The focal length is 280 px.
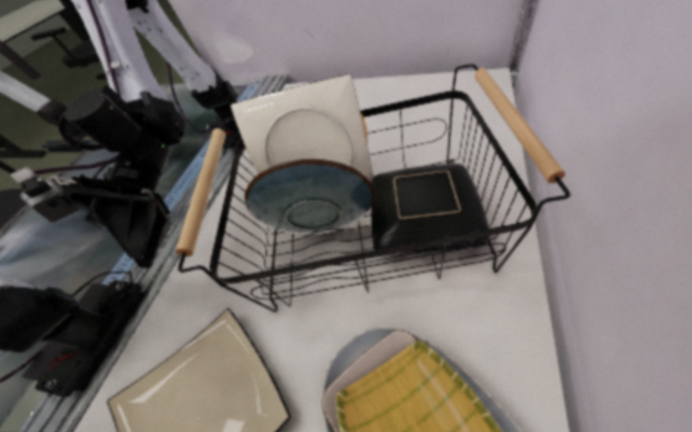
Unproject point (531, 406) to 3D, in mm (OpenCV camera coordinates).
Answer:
(246, 248, 321)

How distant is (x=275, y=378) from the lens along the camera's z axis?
42.1 centimetres

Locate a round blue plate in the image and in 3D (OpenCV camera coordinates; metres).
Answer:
(272, 192), at (-0.101, -0.031, 0.426)

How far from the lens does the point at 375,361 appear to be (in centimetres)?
37.1

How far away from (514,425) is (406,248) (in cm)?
24.1

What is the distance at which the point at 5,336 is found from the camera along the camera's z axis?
0.404 meters

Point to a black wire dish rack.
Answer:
(543, 161)

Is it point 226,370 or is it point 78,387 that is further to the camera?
point 78,387

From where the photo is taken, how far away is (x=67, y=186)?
0.396 meters

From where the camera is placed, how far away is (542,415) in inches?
12.30

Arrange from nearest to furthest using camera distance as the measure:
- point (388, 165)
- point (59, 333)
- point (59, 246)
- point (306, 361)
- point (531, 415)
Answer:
point (531, 415) < point (306, 361) < point (59, 333) < point (388, 165) < point (59, 246)

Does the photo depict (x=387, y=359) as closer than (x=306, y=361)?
Yes

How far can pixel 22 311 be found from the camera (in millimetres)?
415

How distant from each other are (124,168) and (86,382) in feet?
1.240

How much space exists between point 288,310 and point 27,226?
0.813 m

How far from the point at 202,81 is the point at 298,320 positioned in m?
0.605

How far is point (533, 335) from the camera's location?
0.371 m

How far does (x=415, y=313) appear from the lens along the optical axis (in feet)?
1.417

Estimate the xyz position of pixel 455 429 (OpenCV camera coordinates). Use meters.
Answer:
(0.135, 0.258, 0.302)
